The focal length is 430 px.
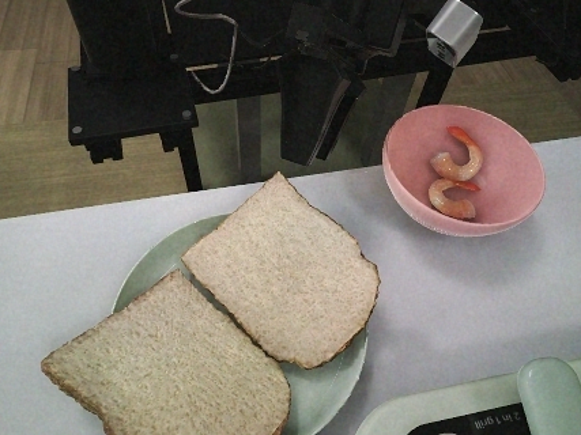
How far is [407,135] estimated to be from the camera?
0.397 meters

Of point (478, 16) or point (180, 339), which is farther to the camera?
point (180, 339)

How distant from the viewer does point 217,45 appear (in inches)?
22.26

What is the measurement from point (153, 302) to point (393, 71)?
1.520 ft

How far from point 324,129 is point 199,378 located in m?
0.183

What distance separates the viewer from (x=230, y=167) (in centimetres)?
96.1

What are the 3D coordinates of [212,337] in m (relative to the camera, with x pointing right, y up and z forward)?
(-0.053, -0.082, 0.296)

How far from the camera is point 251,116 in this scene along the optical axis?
75.7cm

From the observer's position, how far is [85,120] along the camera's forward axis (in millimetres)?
431

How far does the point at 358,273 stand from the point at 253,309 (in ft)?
0.258

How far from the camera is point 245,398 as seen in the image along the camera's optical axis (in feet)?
0.886

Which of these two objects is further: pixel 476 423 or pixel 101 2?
pixel 101 2

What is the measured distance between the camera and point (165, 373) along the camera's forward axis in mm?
270

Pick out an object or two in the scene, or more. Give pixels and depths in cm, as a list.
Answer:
- bread slice (147, 378): 26.5 cm
- pink bowl (519, 173): 37.7 cm
- shrimp (449, 167): 39.8 cm

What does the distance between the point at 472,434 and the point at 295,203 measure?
0.189 m

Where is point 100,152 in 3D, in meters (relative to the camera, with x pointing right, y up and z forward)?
(-0.193, 0.065, 0.441)

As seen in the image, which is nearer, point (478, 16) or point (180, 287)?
point (478, 16)

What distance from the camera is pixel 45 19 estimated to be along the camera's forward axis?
1758mm
